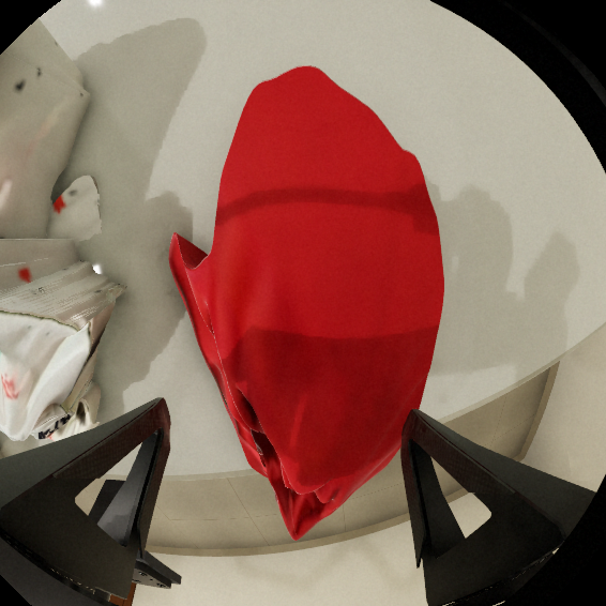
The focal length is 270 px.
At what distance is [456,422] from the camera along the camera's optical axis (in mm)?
1305

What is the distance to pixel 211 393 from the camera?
17.5 centimetres

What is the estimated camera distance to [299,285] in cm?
8.9

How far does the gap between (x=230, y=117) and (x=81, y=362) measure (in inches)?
6.44

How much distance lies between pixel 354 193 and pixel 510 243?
19.0 cm

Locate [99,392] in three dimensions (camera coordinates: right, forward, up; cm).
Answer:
(-16.0, 15.9, -6.9)

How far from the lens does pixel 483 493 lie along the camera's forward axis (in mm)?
45

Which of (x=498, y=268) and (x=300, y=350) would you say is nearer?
(x=300, y=350)

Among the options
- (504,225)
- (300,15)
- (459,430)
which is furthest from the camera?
(459,430)

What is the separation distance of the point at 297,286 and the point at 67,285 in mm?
132

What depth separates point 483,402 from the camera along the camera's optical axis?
0.720 ft

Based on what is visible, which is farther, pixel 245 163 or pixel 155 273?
pixel 155 273

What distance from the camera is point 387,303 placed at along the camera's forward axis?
9.1 centimetres

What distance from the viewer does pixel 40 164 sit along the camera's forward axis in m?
0.090

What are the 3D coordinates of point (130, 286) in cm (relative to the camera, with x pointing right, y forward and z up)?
(-11.2, 14.8, 1.2)

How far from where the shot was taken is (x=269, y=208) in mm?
86

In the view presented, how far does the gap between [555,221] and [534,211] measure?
0.149 feet

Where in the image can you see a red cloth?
(302, 334)
